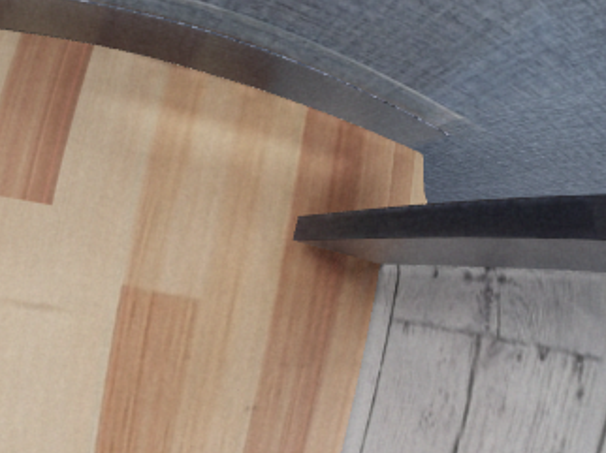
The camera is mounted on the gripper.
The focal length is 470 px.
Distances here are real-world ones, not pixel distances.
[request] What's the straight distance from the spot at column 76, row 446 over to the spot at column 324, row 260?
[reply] Approximately 0.125 m.
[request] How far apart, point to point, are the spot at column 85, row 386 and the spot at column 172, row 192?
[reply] Approximately 0.079 m.
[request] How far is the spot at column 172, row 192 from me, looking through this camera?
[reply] Approximately 0.168 m.
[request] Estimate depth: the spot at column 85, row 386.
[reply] Approximately 0.146 m.
